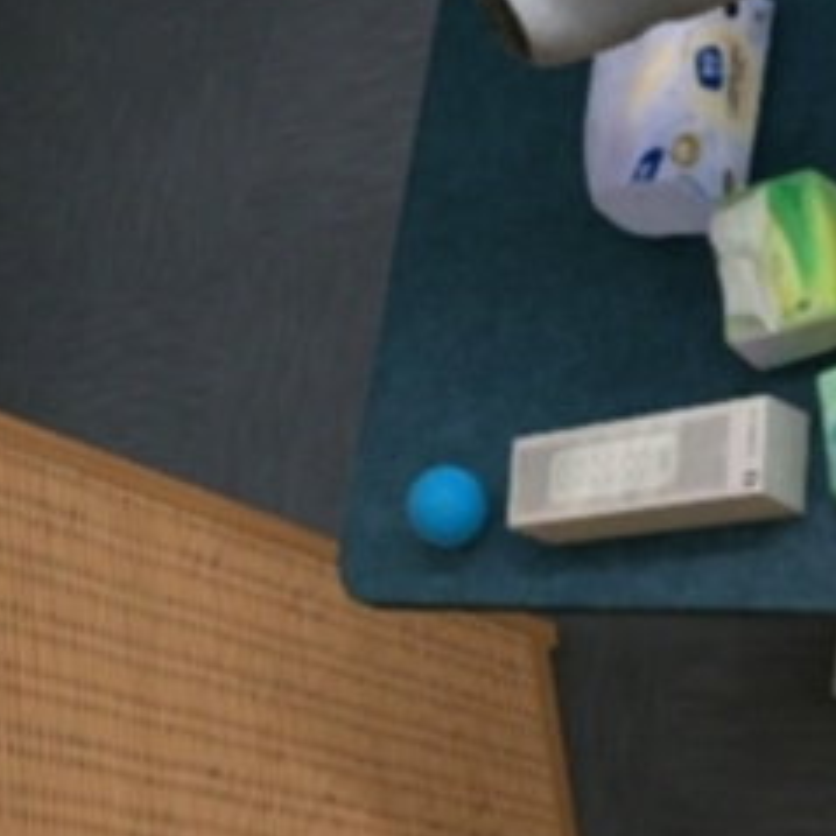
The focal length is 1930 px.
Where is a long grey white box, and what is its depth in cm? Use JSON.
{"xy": [718, 449], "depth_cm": 147.1}
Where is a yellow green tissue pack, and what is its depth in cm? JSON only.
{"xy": [785, 288], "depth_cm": 147.0}
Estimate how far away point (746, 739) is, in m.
2.38
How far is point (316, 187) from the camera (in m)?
3.13
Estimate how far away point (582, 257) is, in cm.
168.6
